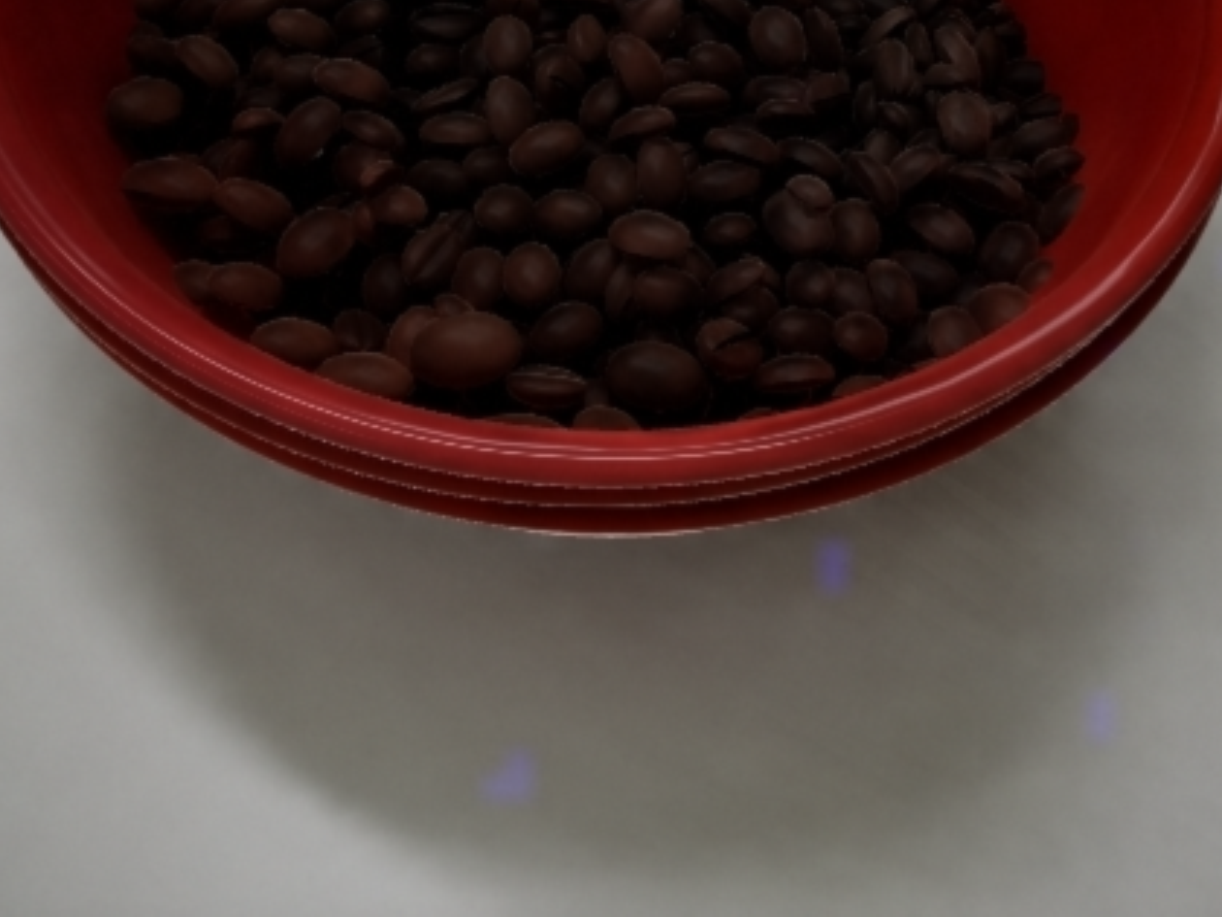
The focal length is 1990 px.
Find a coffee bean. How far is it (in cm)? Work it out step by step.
Position in the image: (434, 347)
Edges: (410, 350), (520, 350)
Apparent span = 520 - 410 = 110 px
Real span ~ 1.3 cm
Distance = focal length * real span / apparent span = 1990 * 1.3 / 110 = 23.5 cm
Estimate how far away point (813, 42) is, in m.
0.273
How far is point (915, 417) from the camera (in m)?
0.209
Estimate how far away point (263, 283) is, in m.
0.247
